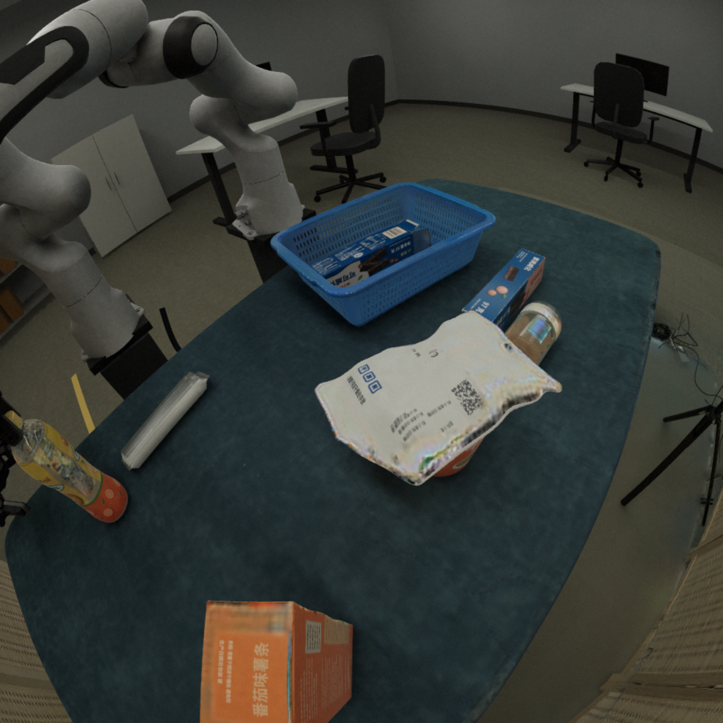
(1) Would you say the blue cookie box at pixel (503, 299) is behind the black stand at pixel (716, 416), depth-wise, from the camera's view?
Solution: no
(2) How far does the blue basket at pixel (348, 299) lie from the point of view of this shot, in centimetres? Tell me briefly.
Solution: Somewhere near 54.0 cm.
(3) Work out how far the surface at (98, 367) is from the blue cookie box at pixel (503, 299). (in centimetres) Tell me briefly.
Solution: Roughly 79.0 cm.
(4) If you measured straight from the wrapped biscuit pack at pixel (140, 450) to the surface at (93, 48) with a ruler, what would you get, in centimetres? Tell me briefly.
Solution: About 53.9 cm apart.
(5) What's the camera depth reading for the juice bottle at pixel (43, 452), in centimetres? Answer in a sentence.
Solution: I'd estimate 30.8 cm.
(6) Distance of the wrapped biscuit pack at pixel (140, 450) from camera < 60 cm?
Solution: yes
